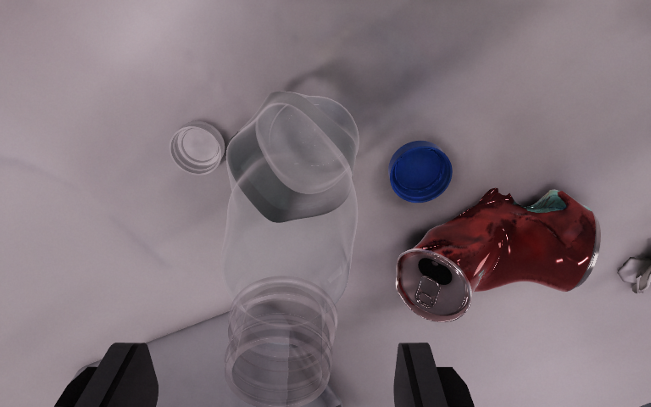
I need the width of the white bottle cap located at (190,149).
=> About 32 millimeters across.
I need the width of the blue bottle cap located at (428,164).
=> About 41 millimeters across.
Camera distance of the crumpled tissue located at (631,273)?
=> Estimated at 319 millimeters.
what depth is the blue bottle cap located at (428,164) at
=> 278 millimeters.
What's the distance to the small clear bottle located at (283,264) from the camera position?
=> Its depth is about 125 millimeters.
